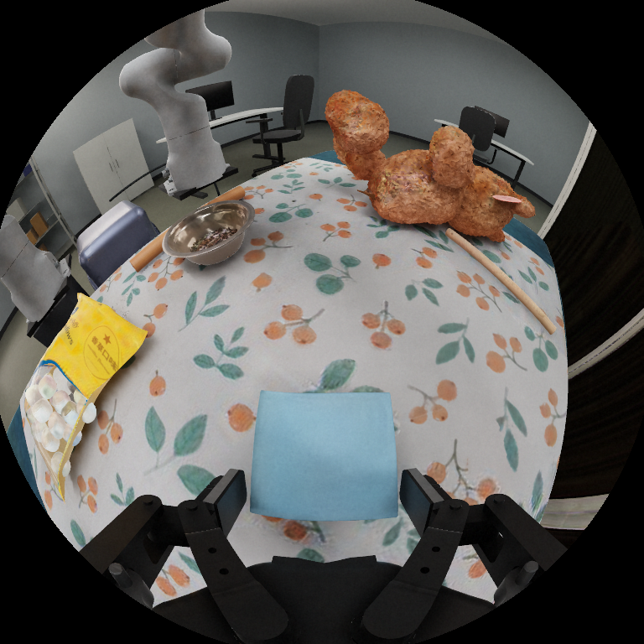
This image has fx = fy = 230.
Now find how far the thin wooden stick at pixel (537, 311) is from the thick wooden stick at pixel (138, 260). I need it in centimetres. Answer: roughly 59.7 centimeters
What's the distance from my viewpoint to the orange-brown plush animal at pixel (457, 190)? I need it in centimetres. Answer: roughly 25.1 centimeters
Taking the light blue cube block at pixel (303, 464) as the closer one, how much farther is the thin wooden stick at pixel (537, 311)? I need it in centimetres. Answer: roughly 12.9 centimeters
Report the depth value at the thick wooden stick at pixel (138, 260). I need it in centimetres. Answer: roughly 26.6 centimeters
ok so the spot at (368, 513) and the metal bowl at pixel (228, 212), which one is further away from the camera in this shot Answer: the metal bowl at pixel (228, 212)
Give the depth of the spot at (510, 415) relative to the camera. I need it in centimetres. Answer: roughly 16.9 centimeters
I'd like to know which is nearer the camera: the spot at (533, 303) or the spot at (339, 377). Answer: the spot at (339, 377)
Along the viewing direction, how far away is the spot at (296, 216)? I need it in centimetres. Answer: roughly 33.9 centimeters
